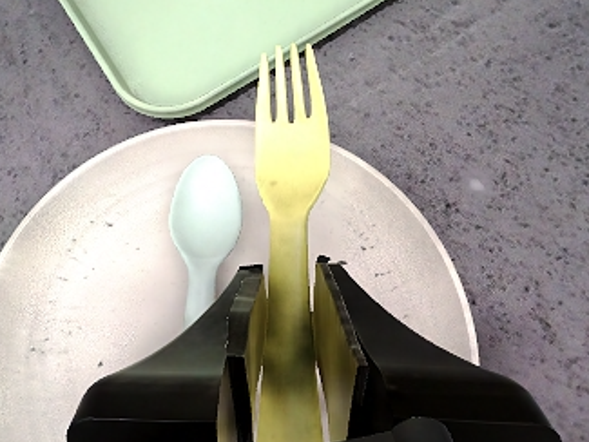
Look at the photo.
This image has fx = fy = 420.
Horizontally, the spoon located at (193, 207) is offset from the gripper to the left.
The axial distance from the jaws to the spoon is 7.1 cm.
